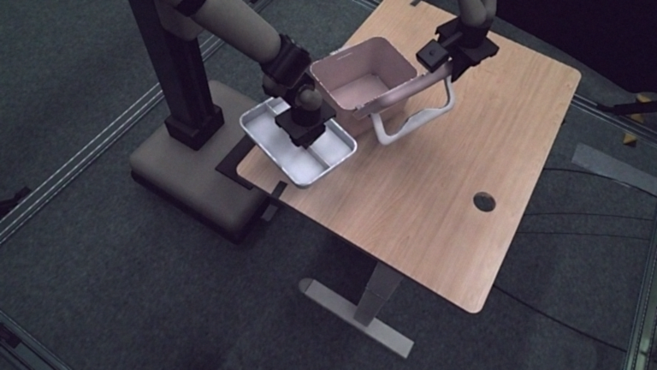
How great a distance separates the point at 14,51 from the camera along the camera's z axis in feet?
6.315

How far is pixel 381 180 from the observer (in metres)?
0.991

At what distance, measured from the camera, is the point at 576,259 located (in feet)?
5.292

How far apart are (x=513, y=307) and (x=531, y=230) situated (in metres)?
0.323

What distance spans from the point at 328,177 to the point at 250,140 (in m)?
0.629

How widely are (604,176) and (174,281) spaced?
173.1 cm

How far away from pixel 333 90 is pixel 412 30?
33.7cm

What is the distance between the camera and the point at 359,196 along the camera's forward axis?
38.04 inches

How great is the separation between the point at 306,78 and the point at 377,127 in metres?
0.219

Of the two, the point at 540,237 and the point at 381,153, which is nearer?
the point at 381,153

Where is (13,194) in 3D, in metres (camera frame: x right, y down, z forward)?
(-1.147, 0.036, 1.585)

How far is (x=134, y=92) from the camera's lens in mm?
1860

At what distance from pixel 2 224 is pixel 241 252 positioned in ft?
2.707

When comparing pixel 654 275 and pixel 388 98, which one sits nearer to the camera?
pixel 388 98

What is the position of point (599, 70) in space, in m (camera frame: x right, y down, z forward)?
(1.307, -0.551, 2.103)

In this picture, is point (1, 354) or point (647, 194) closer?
point (1, 354)

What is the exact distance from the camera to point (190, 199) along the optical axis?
4.682 feet

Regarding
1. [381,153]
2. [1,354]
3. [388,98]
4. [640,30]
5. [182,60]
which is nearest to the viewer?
[388,98]

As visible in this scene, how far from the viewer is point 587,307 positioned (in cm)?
152.4

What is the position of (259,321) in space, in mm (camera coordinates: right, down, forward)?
(-225, 446, 1424)

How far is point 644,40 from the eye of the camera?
1.918 metres

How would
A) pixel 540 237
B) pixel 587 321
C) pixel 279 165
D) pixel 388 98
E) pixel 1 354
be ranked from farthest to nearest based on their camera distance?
pixel 540 237 > pixel 587 321 > pixel 1 354 > pixel 279 165 > pixel 388 98

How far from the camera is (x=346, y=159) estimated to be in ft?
2.876
